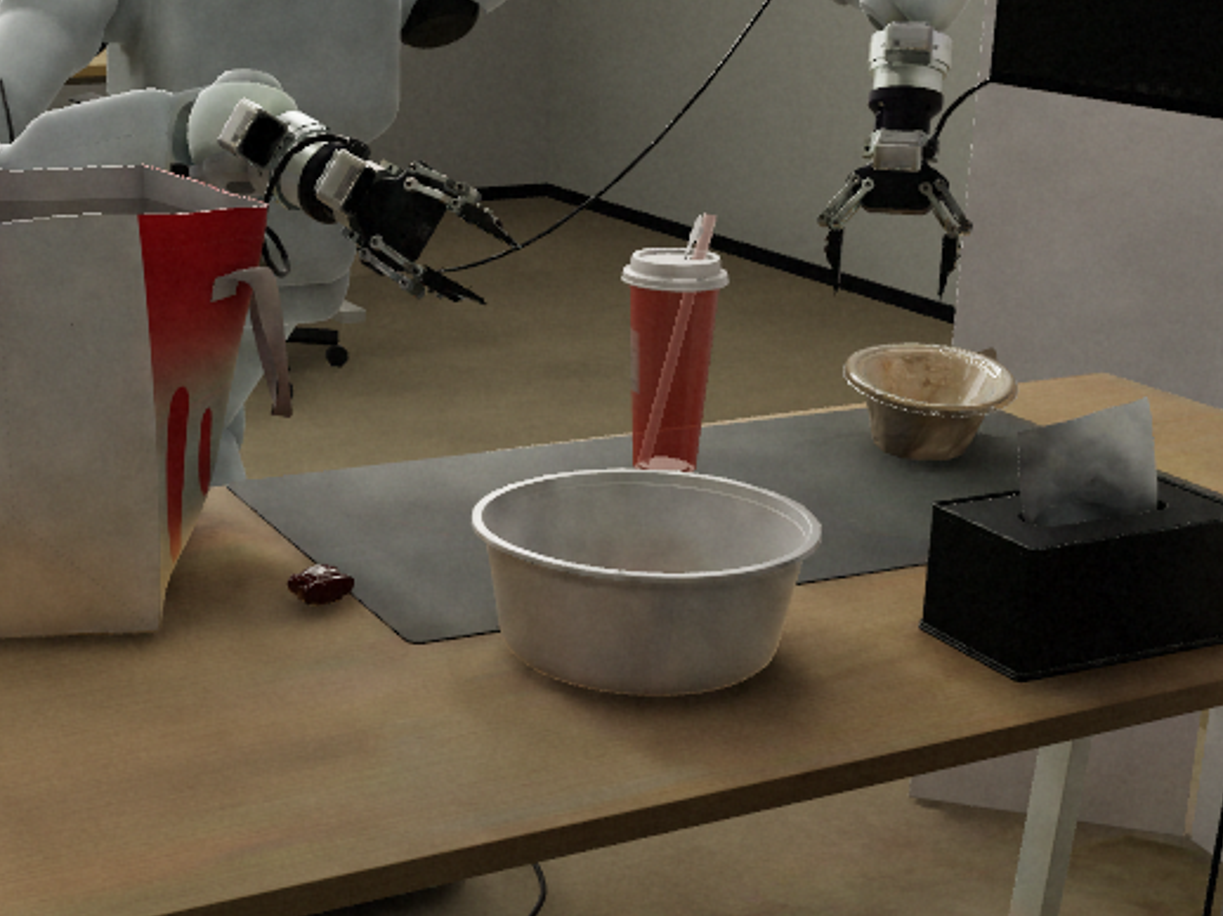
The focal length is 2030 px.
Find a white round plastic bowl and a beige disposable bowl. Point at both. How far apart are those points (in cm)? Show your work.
White round plastic bowl: at (728, 586), depth ≈ 130.6 cm
Beige disposable bowl: at (921, 404), depth ≈ 179.2 cm
Difference across the image ≈ 27.9 cm
Depth difference = 179.2 − 130.6 = 48.6 cm
Distance = √(difference across the image² + depth difference²) = √(27.9² + 48.6²) = 56.0 cm
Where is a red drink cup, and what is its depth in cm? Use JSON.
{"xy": [657, 345], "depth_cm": 175.8}
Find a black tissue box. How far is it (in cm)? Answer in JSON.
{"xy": [1061, 579], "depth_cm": 136.1}
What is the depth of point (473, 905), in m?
2.549
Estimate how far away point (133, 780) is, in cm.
121.1
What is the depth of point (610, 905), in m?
2.555
